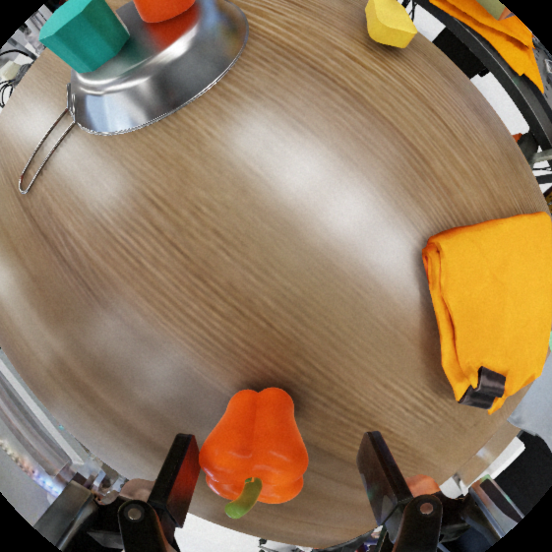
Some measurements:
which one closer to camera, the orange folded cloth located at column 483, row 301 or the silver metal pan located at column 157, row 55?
silver metal pan
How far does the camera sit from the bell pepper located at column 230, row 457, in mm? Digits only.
71
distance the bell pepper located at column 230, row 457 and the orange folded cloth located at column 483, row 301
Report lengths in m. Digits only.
0.151
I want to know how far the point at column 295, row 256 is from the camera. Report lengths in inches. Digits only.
4.5
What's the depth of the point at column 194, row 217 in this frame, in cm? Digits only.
11.1
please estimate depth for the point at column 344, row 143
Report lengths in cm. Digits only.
10.8
